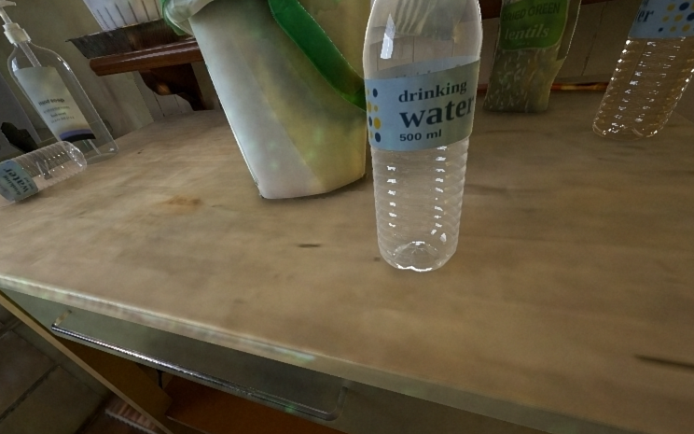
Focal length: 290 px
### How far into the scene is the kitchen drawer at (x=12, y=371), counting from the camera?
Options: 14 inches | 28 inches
28 inches

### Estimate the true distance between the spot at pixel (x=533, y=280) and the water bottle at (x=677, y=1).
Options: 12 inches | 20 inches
12 inches

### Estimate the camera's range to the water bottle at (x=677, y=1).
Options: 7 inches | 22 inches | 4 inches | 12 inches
12 inches

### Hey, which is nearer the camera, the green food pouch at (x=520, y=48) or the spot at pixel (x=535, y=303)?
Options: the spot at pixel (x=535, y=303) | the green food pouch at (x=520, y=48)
the spot at pixel (x=535, y=303)

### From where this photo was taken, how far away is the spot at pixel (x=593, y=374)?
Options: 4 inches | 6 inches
6 inches

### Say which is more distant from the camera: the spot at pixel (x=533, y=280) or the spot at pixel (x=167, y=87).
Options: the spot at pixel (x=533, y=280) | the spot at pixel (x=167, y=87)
the spot at pixel (x=167, y=87)

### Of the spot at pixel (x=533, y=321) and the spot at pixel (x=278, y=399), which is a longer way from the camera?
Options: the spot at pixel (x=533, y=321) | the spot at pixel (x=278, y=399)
the spot at pixel (x=278, y=399)

